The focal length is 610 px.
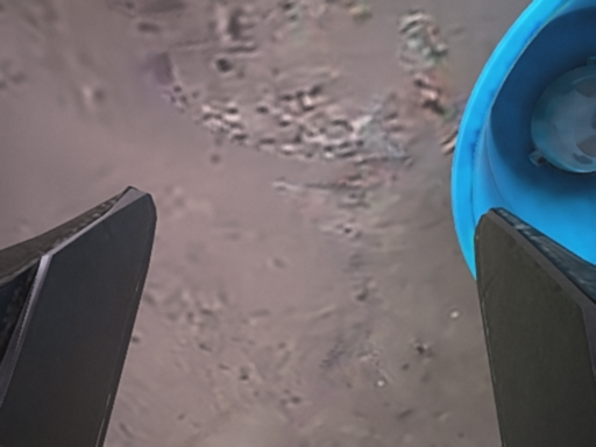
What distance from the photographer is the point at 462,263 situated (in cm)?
34.3

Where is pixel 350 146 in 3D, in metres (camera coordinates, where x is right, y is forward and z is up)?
(0.028, 0.318, 0.040)

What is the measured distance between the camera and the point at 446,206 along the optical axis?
0.330 metres

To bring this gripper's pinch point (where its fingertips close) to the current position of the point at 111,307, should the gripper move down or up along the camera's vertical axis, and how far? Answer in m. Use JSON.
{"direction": "down", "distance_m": 0.024}

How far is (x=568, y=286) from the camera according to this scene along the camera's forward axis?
0.316 feet

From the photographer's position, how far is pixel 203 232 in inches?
13.44

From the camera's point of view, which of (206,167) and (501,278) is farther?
(206,167)

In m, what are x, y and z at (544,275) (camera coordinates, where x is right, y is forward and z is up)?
(0.042, 0.104, -0.009)

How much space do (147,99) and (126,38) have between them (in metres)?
0.031

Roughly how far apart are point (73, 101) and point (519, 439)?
10.79 inches

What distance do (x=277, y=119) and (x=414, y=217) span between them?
91 millimetres

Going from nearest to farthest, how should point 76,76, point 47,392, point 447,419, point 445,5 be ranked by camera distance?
point 47,392 < point 445,5 < point 76,76 < point 447,419

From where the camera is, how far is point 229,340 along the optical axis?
36.9 centimetres

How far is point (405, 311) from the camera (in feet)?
1.169

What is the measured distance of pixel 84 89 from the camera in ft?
1.024

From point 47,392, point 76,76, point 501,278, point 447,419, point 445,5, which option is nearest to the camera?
point 47,392

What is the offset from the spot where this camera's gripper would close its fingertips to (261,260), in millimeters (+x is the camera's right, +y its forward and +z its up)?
(-24, 203, -28)

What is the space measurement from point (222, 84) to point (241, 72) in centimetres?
1.1

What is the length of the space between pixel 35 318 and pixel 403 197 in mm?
257

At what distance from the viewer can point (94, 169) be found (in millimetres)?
329

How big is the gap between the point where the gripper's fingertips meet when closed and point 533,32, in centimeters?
9.9

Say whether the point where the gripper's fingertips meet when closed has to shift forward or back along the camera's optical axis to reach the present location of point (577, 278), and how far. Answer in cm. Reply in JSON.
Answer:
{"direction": "back", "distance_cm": 4.5}

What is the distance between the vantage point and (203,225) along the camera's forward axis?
1.115ft

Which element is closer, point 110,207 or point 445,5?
point 110,207

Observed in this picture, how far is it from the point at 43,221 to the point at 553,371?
306 mm

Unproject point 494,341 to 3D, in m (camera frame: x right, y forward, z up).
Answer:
(0.043, 0.133, -0.026)

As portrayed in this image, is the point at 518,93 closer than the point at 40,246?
No
